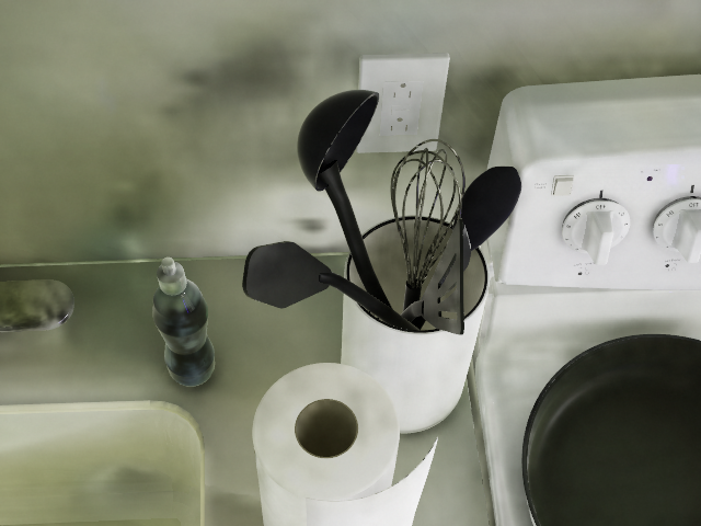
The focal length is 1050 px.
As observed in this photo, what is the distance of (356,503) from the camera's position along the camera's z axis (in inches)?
24.77

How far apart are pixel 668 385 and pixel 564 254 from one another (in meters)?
0.209

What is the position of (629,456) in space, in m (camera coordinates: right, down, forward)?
(0.250, 0.173, 0.939)

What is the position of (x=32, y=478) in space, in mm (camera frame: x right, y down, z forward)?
(-330, 223, 1087)

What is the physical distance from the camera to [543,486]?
92.0cm

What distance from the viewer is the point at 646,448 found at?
943 mm

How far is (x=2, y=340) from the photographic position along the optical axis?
3.300ft

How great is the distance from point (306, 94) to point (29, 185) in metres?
0.276

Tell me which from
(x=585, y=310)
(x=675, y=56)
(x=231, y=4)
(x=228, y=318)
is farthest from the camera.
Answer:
(x=228, y=318)

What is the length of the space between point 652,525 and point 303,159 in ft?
1.470

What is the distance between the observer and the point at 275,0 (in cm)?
78.5

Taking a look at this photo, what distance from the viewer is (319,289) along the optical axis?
29.62 inches

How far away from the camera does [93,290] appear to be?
1.039 metres

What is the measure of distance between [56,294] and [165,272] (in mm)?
233

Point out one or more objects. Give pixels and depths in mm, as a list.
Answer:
- white paper towel roll [346, 437]: 695 mm
- black ladle [321, 145]: 733 mm
- stove knob [593, 235]: 819 mm
- black spatula [279, 281]: 723 mm
- dish soap bottle [191, 317]: 879 mm
- whisk [411, 289]: 886 mm

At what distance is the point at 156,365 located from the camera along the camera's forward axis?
3.264 feet

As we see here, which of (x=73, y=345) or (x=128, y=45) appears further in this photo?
(x=73, y=345)

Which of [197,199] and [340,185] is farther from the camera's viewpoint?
[197,199]
